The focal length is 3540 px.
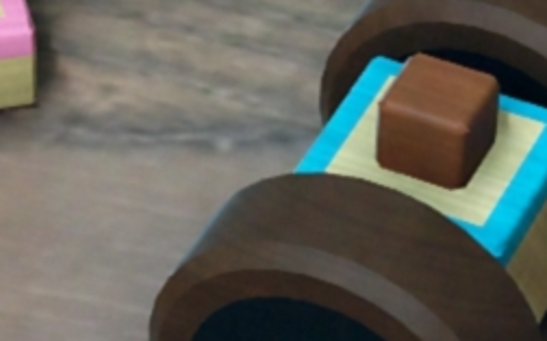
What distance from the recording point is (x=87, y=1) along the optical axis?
0.571 meters

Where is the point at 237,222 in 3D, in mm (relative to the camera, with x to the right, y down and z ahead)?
(-5, 7, 462)

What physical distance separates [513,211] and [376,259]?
0.029 metres

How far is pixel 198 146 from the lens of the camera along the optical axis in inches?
21.45

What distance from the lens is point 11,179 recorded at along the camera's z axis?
21.18 inches

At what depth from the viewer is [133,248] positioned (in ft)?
1.729

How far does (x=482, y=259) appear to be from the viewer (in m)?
0.458

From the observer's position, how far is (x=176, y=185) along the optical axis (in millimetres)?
538

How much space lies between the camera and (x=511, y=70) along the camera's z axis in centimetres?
49.2

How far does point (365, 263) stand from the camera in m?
0.450

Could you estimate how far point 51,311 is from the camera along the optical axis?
20.34 inches

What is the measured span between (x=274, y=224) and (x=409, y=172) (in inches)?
1.09

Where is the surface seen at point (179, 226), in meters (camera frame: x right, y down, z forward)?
(-0.014, 0.008, 0.531)

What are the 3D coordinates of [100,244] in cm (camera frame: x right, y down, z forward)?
(-2.6, 1.1, 52.8)
